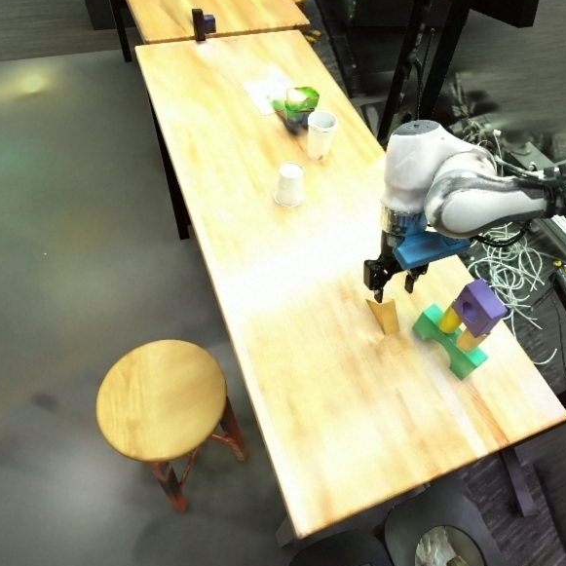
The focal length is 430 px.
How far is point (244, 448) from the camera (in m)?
1.570
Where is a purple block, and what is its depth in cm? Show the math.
Pixel: (471, 309)
Edges: (463, 288), (493, 327)
Size in the image = sqrt((493 - 463)^2 + (327 - 288)^2) = 49 px
Actual size ≈ 8.8 cm
Depth = focal length * actual size / size in the image = 430 * 8.8 / 49 = 77.2 cm
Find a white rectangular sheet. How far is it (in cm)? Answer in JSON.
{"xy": [268, 94], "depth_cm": 134.3}
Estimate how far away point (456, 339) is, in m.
0.852
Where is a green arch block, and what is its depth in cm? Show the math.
Pixel: (433, 313)
Edges: (420, 314), (475, 369)
Size in the image = sqrt((475 - 420)^2 + (369 - 314)^2) = 78 px
Actual size ≈ 14.9 cm
Depth = focal length * actual size / size in the image = 430 * 14.9 / 78 = 82.1 cm
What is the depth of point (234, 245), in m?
1.015
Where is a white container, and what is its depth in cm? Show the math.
Pixel: (319, 123)
Edges: (322, 111), (322, 160)
Size in the image = 160 - 111 = 49 px
Actual size ≈ 12.7 cm
Depth = focal length * actual size / size in the image = 430 * 12.7 / 49 = 111.4 cm
